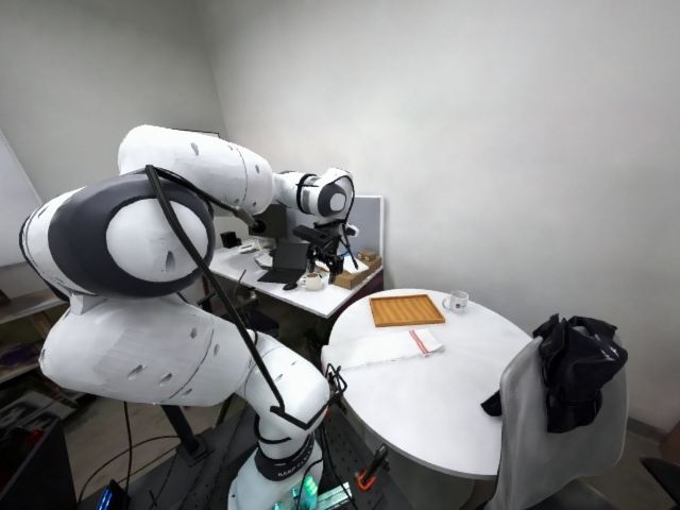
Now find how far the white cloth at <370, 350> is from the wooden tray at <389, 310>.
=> 30 cm.
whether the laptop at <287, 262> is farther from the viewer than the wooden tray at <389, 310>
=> Yes.
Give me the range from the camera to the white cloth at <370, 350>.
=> 92 cm.
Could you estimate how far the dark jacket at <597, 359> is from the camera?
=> 49 cm.
